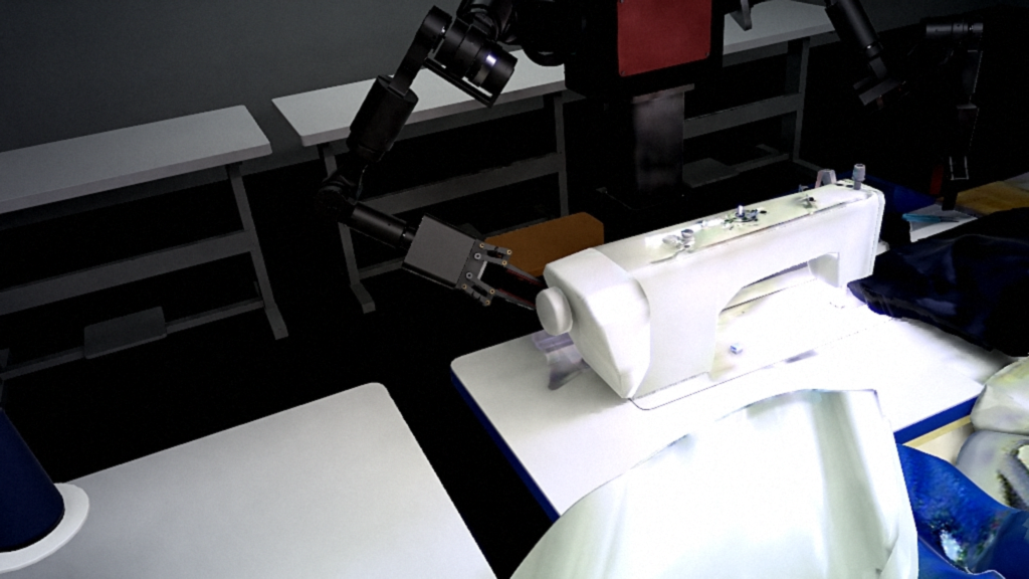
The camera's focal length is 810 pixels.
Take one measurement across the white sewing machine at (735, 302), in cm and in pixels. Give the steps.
True size ≈ 27.7 cm
Endpoints: (707, 216), (758, 369)
Apparent size = √((758 - 707)² + (369 - 216)²) = 161 px
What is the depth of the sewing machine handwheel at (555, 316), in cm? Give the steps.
True size ≈ 7.0 cm
Endpoints: (546, 289), (561, 333)
Apparent size = √((561 - 546)² + (333 - 289)²) = 46 px
Distance from the camera = focal length · true size / apparent size = 810 · 7.0 / 46 = 123.3 cm
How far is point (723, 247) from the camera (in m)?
1.258
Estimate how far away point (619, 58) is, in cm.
169.3
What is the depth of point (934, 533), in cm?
97.3
